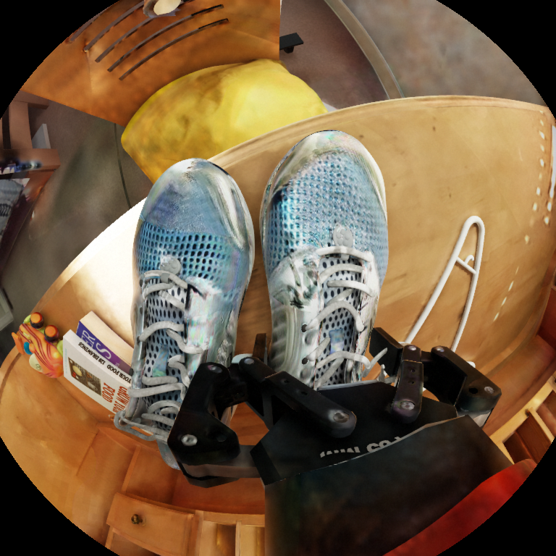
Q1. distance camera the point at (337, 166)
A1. 0.106 m or so.

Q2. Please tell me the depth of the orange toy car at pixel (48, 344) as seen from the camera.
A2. Its depth is about 0.191 m.

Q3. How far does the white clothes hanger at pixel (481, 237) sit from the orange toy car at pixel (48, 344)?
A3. approx 0.600 m

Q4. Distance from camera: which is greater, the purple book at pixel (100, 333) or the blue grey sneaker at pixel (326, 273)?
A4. The more distant is the purple book.

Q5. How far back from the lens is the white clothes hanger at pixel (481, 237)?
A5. 0.173 m, roughly.

